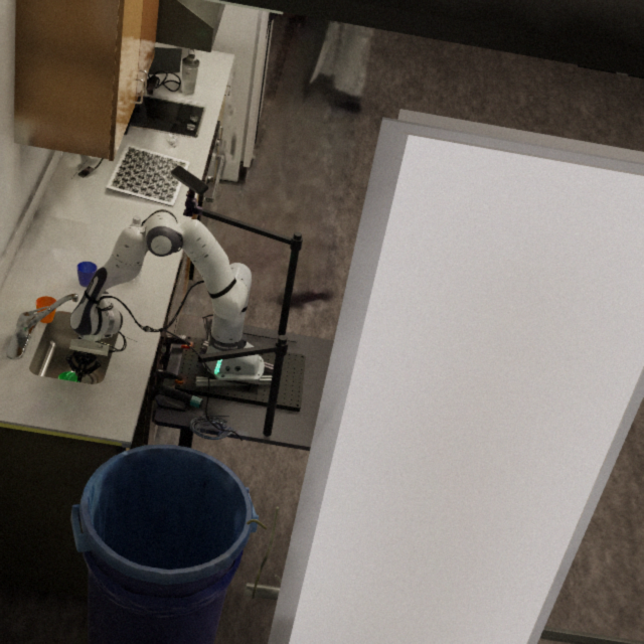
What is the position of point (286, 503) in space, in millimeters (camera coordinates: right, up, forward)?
(-152, -774, 5239)

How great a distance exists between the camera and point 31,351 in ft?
14.463

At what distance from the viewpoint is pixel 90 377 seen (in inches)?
180.69

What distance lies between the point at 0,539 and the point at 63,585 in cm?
31.2

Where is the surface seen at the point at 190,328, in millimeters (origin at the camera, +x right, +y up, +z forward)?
(-501, -25, 4690)

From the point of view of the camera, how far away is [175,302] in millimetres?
5077

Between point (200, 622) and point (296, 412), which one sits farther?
point (296, 412)

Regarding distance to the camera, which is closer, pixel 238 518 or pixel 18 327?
pixel 238 518

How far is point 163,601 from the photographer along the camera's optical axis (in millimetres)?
3847

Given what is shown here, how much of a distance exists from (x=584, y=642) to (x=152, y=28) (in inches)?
116.89

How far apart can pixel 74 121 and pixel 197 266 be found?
30.91 inches

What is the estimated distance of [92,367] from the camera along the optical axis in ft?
14.543

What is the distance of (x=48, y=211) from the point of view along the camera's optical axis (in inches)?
201.37

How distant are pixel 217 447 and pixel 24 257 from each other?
123.3cm

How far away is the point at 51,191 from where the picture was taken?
5236mm

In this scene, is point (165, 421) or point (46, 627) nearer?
point (165, 421)

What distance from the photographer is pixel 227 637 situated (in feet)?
15.234
